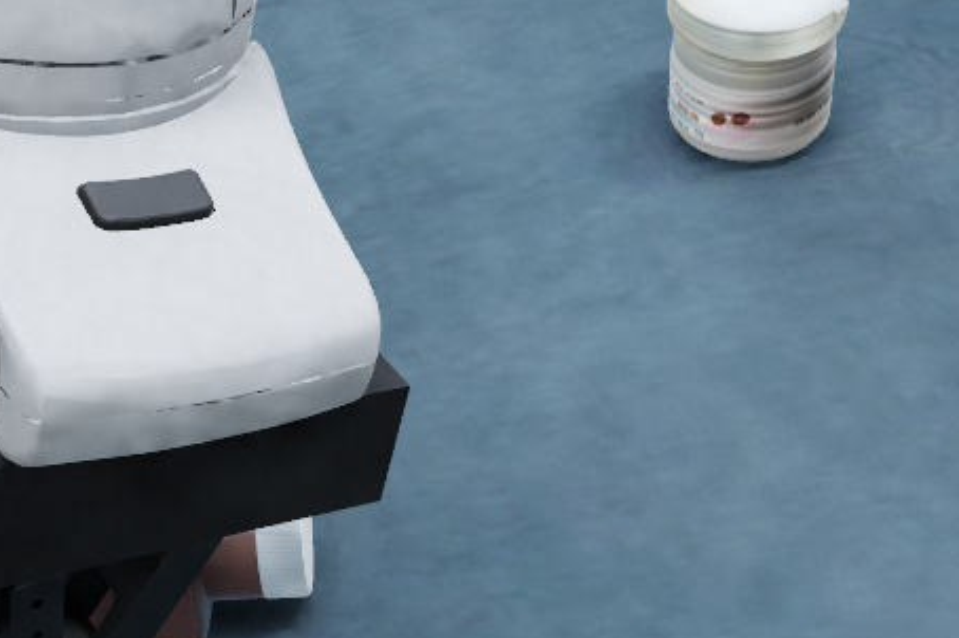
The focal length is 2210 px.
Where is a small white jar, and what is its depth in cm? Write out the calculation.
Location: (702, 98)
Edges: (670, 94), (832, 98)
Apparent size = sqrt((832 - 670)**2 + (98 - 94)**2) = 162 px
Actual size ~ 4.8 cm
Distance = focal length * actual size / apparent size = 2210 * 4.8 / 162 = 65.5 cm
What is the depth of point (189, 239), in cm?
34.2
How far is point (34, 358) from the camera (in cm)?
32.0
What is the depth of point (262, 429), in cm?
36.2
